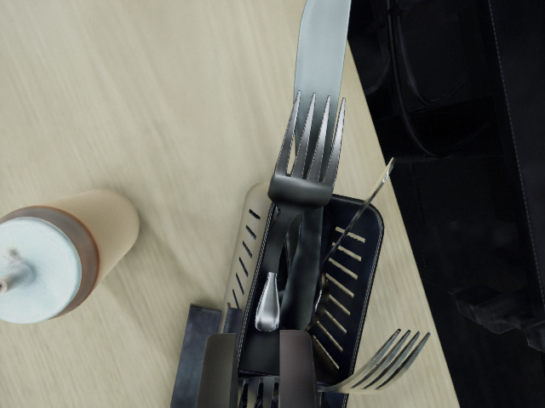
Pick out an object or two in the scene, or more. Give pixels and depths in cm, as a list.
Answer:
- brown sauce bottle (101, 242): 22.2 cm
- utensil (271, 319): 31.0 cm
- fork (282, 189): 21.8 cm

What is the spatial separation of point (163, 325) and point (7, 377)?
10.8 cm

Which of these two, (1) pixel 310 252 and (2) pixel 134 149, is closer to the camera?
(1) pixel 310 252

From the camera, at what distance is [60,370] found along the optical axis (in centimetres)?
34.6

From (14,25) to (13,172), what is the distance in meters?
0.095

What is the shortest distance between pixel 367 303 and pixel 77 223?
14.2cm

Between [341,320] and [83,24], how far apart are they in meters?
0.247

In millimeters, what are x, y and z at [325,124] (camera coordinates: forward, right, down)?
(204, 21, -32)

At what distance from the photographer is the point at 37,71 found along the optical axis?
0.329 m

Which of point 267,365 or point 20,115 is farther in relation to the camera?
point 20,115

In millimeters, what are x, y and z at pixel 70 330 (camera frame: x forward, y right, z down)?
(345, -137, 86)

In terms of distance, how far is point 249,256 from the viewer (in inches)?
10.79

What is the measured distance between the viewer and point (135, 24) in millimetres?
335

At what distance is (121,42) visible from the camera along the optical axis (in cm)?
33.5

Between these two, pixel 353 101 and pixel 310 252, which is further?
pixel 353 101

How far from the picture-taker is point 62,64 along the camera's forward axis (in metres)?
0.331

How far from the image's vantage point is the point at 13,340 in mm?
341

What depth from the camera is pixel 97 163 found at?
33.9 cm
